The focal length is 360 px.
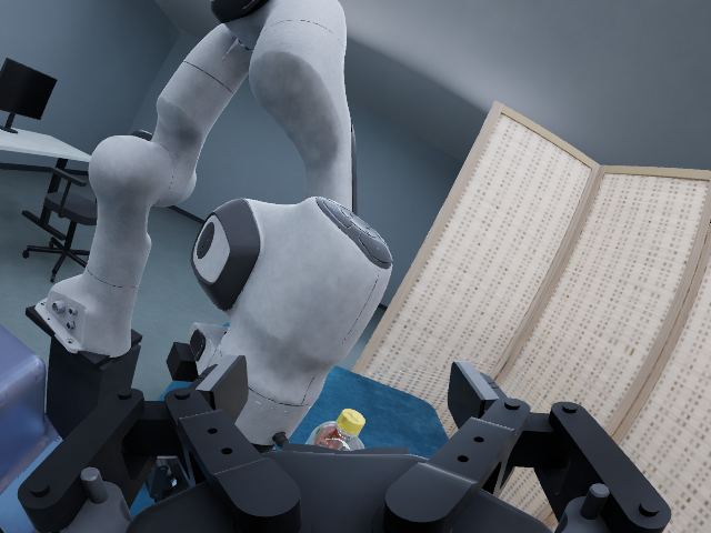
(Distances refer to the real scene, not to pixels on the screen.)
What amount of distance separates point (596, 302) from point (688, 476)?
23.01 inches

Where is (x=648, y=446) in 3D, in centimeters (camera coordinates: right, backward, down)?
(66.3, -53.7, 40.9)

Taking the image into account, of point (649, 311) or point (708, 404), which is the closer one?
point (708, 404)

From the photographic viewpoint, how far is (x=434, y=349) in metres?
1.153

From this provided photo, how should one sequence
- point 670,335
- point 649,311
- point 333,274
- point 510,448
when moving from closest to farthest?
1. point 510,448
2. point 333,274
3. point 670,335
4. point 649,311

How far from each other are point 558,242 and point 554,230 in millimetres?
44

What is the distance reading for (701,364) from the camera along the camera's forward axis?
0.496 m

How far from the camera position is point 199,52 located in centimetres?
45.3

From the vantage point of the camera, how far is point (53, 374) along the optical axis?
503 mm

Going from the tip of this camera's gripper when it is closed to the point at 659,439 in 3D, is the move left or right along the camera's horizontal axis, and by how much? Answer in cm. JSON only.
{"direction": "right", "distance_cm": 68.0}

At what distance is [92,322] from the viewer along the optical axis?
1.628 feet

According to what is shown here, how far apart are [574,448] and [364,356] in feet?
3.708

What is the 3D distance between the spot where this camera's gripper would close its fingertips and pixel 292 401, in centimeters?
10.4

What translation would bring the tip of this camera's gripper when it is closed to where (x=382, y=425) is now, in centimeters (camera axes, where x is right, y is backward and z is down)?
(7.1, -68.4, 35.4)

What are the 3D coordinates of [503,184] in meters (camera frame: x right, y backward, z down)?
(0.492, -1.089, -0.271)

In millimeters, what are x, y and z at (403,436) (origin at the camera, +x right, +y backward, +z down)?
(121, -818, 429)

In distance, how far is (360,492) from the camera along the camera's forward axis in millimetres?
63

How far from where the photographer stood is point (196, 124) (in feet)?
1.625

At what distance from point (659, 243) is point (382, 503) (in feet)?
3.560

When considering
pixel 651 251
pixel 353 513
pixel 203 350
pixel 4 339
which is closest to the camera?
pixel 353 513

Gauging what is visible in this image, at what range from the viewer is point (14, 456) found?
1.029 ft

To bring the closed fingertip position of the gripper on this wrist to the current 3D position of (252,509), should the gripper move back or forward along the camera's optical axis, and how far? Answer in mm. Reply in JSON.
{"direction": "back", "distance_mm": 100}

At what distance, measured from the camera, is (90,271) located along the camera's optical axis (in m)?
0.496

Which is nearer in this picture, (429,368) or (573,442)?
(573,442)

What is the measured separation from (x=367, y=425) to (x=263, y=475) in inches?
32.32

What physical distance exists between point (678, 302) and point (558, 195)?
1.861 ft
